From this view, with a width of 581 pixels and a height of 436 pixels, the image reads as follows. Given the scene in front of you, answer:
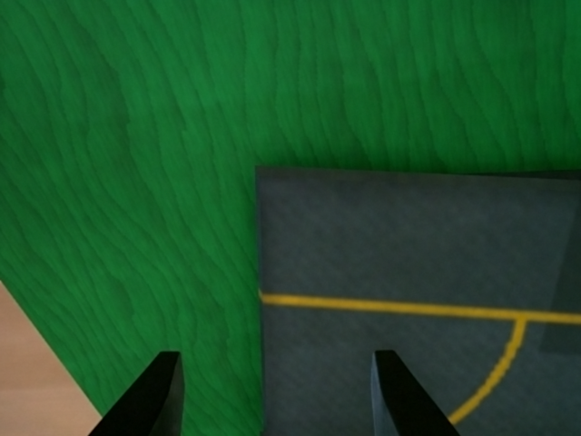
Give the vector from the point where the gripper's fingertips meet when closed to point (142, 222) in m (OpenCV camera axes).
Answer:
(-0.031, -0.029, 0.017)

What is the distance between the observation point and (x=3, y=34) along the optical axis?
12.1 cm

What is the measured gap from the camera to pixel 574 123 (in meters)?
0.121

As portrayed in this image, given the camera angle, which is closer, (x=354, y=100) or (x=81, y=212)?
(x=354, y=100)

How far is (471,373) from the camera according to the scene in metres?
0.142

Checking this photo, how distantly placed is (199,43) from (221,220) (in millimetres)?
41

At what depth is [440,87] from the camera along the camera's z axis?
0.119 metres

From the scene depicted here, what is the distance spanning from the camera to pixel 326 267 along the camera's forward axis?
0.131 meters

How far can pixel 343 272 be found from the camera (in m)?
0.131

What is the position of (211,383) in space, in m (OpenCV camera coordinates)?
(-0.022, 0.046, 0.179)

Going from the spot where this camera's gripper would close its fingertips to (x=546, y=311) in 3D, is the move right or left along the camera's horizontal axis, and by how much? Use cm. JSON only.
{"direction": "right", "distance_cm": 5.4}

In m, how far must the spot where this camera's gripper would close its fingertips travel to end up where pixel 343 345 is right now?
0.019

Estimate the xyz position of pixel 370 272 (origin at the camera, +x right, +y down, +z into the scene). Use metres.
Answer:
(0.016, 0.011, 0.131)

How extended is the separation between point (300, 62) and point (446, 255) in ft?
0.153

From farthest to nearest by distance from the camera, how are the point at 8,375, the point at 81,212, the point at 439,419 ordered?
1. the point at 8,375
2. the point at 81,212
3. the point at 439,419

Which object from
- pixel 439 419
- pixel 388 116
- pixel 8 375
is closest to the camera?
pixel 439 419

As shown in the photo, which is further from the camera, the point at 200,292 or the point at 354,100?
the point at 200,292

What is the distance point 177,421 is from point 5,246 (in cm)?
6.6

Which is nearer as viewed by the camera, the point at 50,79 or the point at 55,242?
the point at 50,79

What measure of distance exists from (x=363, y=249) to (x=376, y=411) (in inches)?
1.21

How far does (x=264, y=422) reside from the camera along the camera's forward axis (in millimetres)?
159

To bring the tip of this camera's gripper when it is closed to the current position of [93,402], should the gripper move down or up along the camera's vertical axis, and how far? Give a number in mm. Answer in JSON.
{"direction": "down", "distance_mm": 25}

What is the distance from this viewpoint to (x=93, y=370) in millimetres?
180

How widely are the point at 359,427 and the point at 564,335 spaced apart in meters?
0.052

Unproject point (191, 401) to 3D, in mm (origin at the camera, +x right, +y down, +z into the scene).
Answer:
(-28, 53, 185)

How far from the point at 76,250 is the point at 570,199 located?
0.108 meters

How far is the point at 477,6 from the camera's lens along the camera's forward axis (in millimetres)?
110
